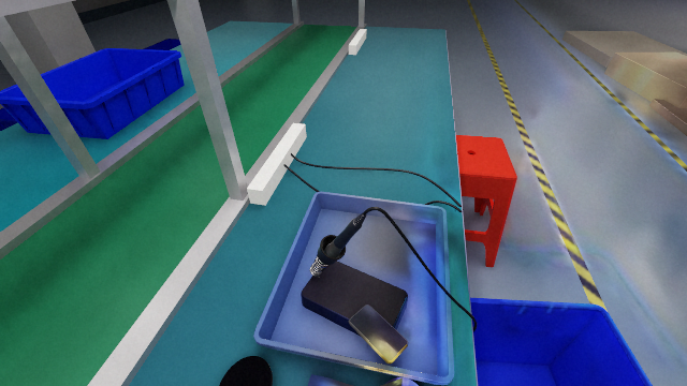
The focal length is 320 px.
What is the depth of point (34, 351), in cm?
47.1
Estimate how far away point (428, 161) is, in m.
0.83
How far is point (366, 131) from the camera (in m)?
0.95
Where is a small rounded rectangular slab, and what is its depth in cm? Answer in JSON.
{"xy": [366, 322], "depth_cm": 45.8}
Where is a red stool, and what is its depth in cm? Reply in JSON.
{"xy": [491, 156], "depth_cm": 123.9}
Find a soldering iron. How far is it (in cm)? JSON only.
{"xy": [331, 249], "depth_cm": 44.5}
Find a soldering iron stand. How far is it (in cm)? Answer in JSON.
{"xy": [329, 284], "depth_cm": 51.3}
